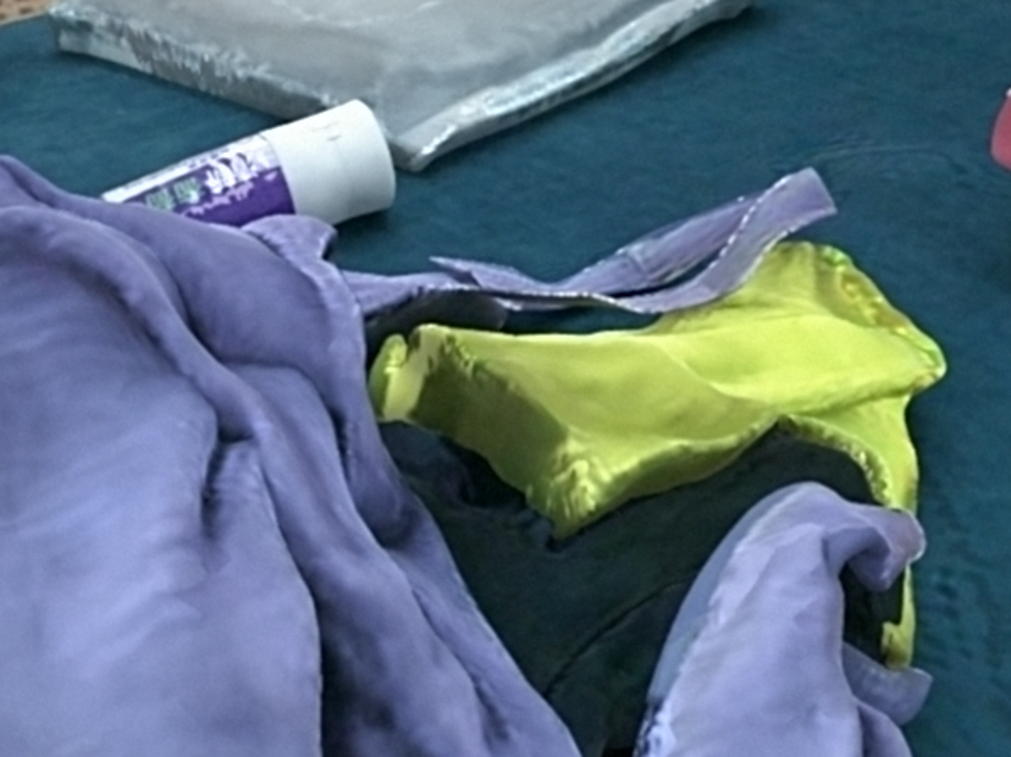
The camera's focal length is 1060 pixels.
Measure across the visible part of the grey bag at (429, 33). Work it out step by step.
Real span ≈ 29.2 cm
Opposite edges: (85, 52), (729, 18)
Span in the image = sqrt((729 - 85)^2 + (52 - 18)^2) = 645 px
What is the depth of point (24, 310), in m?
0.12
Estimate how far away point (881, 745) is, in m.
0.11
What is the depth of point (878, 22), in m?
0.41
